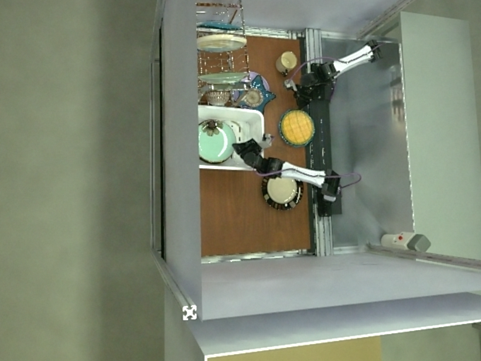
I need to know which is nearer the camera, the cream mug or the metal dish rack located at (240, 87).

The metal dish rack

What's the z-distance of the yellow woven pattern plate located at (292, 122) from the camera? Roughly is fine.

2.1m

Looking at the yellow woven pattern plate located at (292, 122), how wide is it? Roughly is fine.

0.2m

